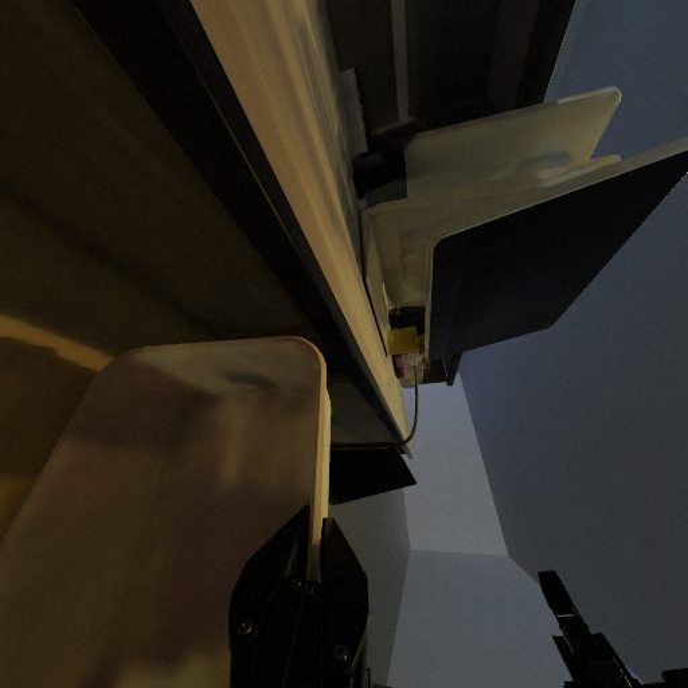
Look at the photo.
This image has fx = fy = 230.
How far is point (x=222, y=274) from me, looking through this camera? 207 millimeters
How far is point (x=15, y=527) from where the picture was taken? 114 millimeters
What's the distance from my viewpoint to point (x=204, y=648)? 135 millimeters
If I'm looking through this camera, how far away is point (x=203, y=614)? 142 millimeters
